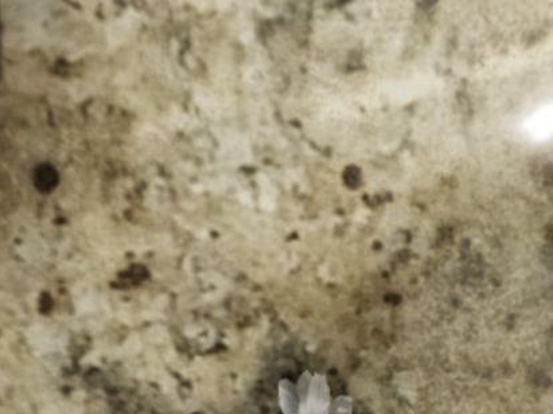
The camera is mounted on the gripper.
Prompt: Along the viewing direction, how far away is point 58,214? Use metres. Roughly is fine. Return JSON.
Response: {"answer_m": 0.08}

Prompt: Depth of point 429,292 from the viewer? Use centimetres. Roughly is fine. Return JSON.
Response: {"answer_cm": 8}

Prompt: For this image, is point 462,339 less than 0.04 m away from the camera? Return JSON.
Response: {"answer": false}

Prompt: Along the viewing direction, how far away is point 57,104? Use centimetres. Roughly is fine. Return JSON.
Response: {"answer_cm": 8}

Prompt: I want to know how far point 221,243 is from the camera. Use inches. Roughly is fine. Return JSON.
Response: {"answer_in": 3}

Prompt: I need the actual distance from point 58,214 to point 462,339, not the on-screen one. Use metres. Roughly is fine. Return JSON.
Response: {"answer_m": 0.13}

